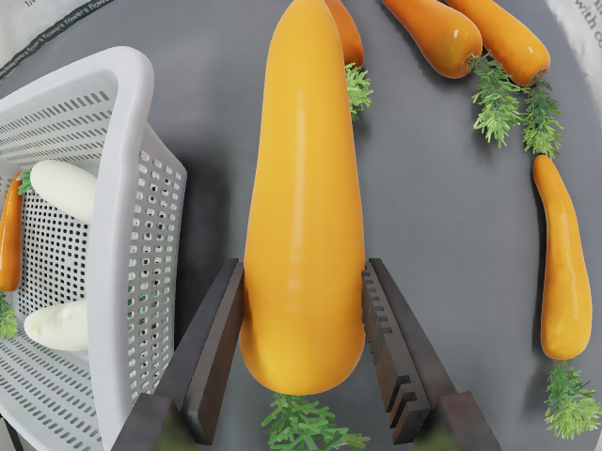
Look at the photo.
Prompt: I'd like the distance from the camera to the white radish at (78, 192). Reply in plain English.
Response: I'd estimate 18.5 centimetres.

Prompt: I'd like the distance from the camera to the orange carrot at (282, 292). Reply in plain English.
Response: I'd estimate 7.5 centimetres.

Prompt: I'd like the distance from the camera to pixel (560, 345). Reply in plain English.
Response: I'd estimate 12.7 centimetres.

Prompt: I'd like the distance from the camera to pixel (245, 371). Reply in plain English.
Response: I'd estimate 19.4 centimetres.

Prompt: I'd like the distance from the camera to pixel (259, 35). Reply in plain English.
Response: I'd estimate 21.6 centimetres.

